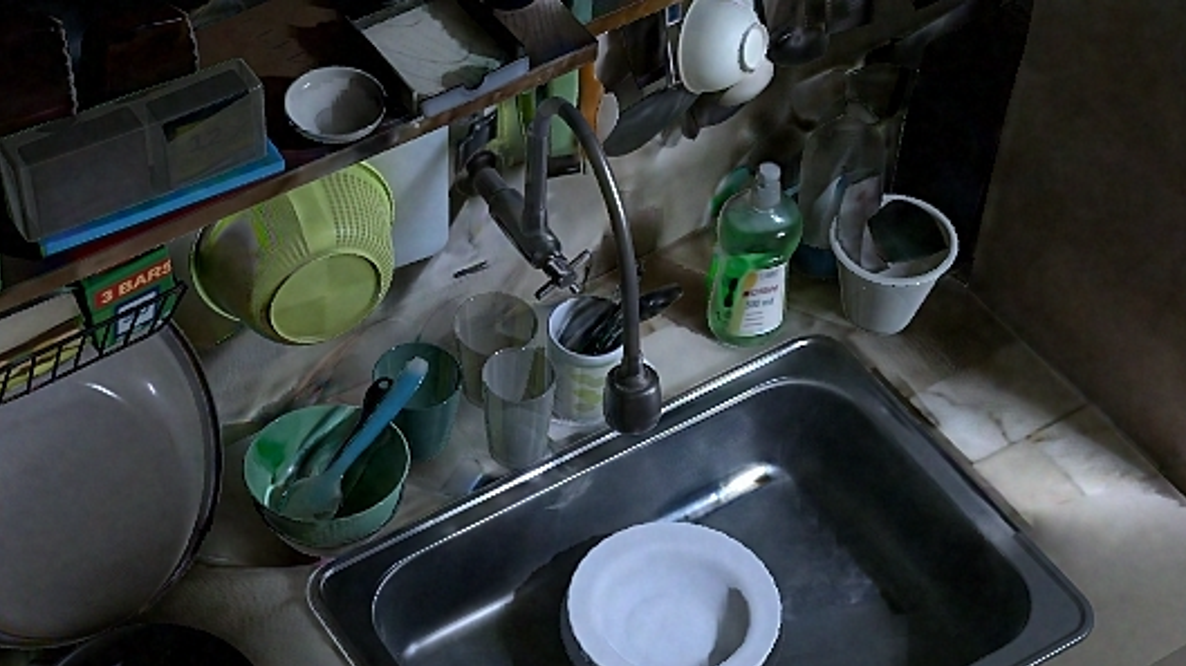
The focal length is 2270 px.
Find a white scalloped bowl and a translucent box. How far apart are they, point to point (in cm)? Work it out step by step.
White scalloped bowl: pixel (714, 633), depth ≈ 221.7 cm
Translucent box: pixel (93, 162), depth ≈ 161.6 cm
Offset across the image ≈ 62.2 cm
Depth offset = 221.7 - 161.6 = 60.1 cm
Total distance = √(offset across the image² + depth offset²) = √(62.2² + 60.1²) = 86.5 cm
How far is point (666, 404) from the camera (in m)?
2.249
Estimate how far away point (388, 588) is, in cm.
215.9
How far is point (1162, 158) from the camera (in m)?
1.995
